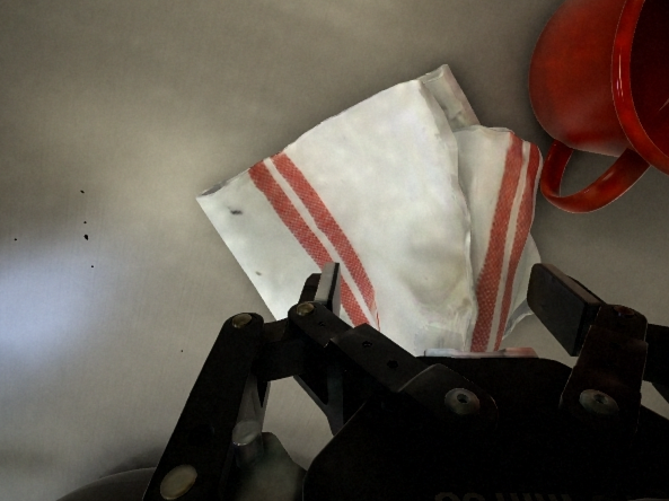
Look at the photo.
The sideways and vertical offset from the gripper's axis to pixel column 504, row 106 is 2 inches right and 3 inches up.
The sideways correction needed to align the end effector with pixel column 88, row 55 is 7 inches left.
Looking down the gripper's axis, the fingertips are behind pixel column 88, row 55 by 2 inches.
